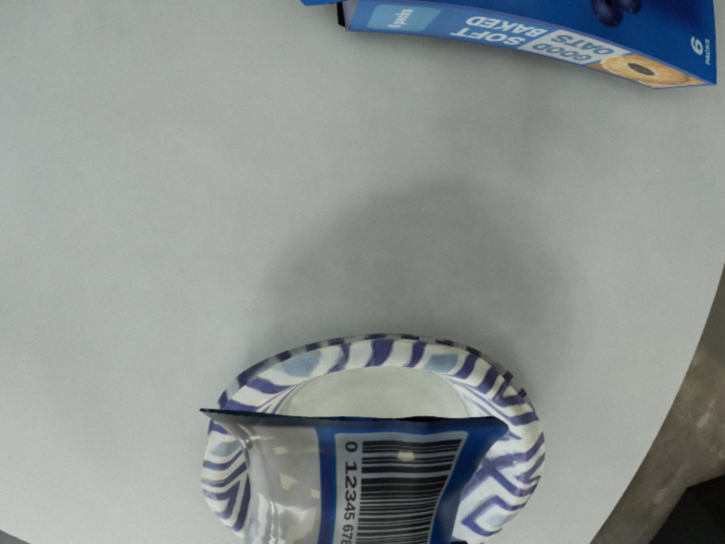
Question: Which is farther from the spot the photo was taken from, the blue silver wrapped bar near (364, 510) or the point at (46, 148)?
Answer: The point at (46, 148)

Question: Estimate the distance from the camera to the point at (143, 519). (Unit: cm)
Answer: ~21.8 centimeters

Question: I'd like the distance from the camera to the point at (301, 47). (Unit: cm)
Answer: ~14.6 centimeters

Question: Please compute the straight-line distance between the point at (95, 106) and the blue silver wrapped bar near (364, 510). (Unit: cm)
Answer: ~18.0 centimeters

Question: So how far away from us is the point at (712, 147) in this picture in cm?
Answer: ~16.5 centimeters

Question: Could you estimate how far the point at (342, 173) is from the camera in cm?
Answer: ~16.2 centimeters

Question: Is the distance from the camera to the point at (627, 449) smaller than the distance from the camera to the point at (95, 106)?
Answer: No

